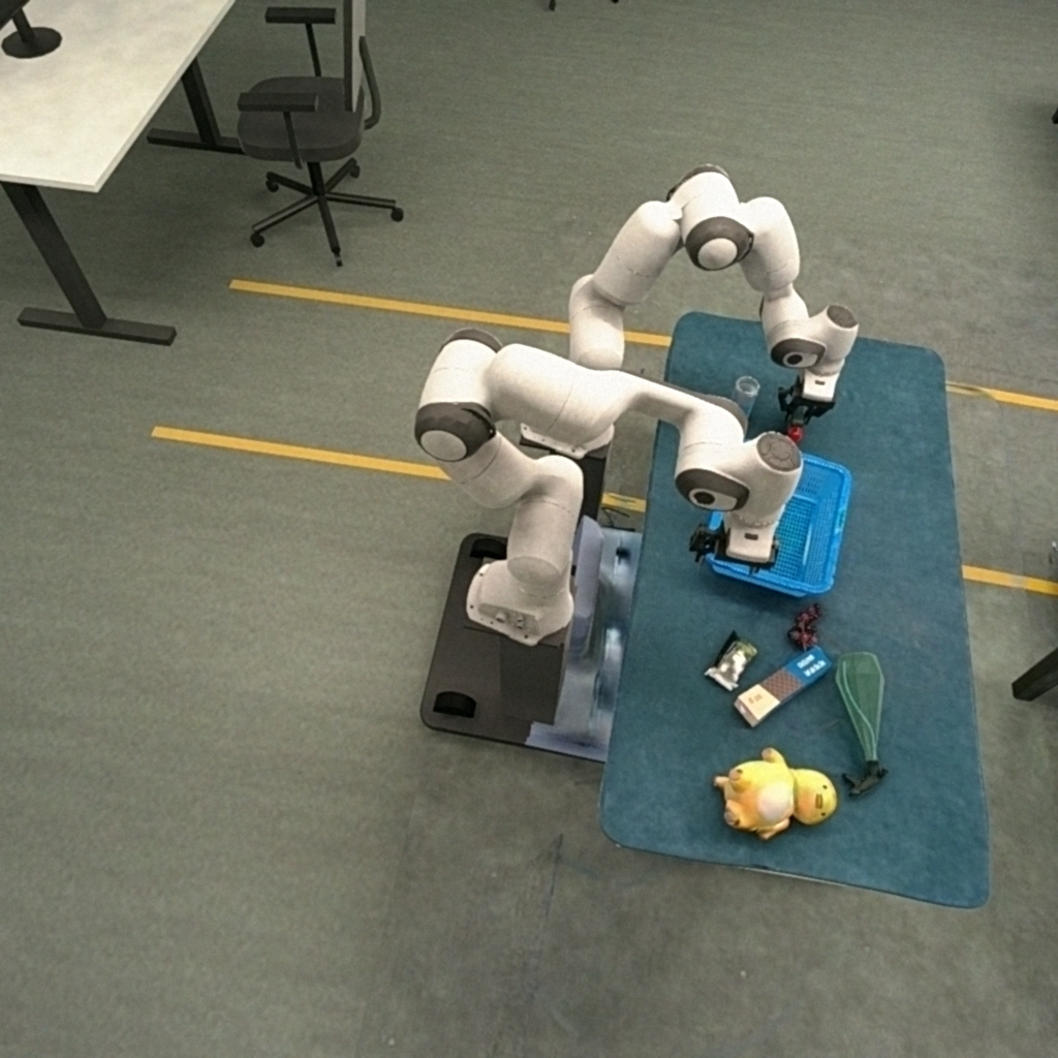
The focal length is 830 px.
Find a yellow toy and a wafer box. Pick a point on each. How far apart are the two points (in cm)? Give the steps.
Yellow toy: at (810, 801), depth ≈ 148.4 cm
Wafer box: at (811, 668), depth ≈ 166.1 cm
Offset in the image plane ≈ 21.5 cm
Depth offset = 166.1 - 148.4 = 17.7 cm
Total distance = sqrt(offset in the image plane^2 + depth offset^2) = sqrt(21.5^2 + 17.7^2) = 27.8 cm
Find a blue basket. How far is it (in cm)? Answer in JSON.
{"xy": [838, 489], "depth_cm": 185.1}
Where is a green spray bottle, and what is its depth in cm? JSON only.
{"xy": [862, 695], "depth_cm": 160.6}
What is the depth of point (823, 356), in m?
1.785
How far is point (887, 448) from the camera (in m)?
2.022
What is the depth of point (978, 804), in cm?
156.5
